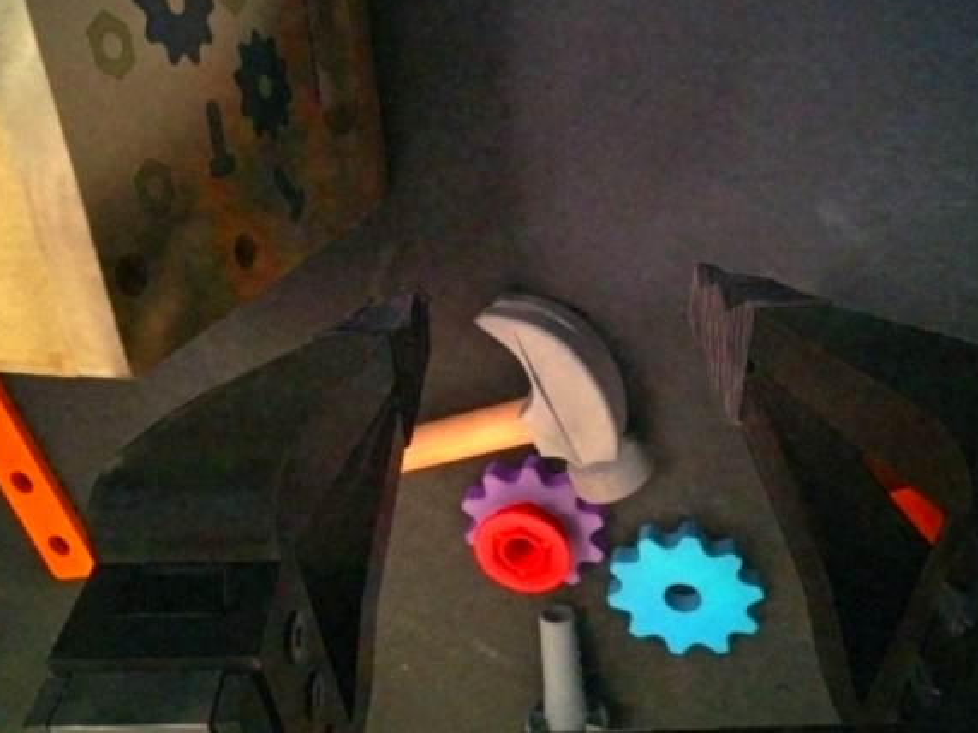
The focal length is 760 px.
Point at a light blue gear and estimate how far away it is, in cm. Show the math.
Location: (704, 620)
Edge pixels: (609, 587), (763, 587)
Size in pixels = 763 − 609 = 154 px
Physical size ≈ 5.4 cm
Depth = focal length × physical size ÷ size in pixels = 760 × 5.4 ÷ 154 = 26.6 cm
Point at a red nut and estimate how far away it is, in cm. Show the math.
Location: (499, 547)
Edge pixels: (508, 507), (536, 592)
Size in pixels = √((536 − 508)² + (592 − 507)²) = 89 px
Physical size ≈ 3.2 cm
Depth = focal length × physical size ÷ size in pixels = 760 × 3.2 ÷ 89 = 27.3 cm
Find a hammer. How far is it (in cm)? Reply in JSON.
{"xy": [566, 375], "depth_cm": 23.0}
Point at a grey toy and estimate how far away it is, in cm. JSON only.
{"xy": [566, 672], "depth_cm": 29.0}
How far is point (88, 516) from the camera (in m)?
0.08
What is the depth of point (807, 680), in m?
0.28
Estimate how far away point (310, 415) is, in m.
0.09
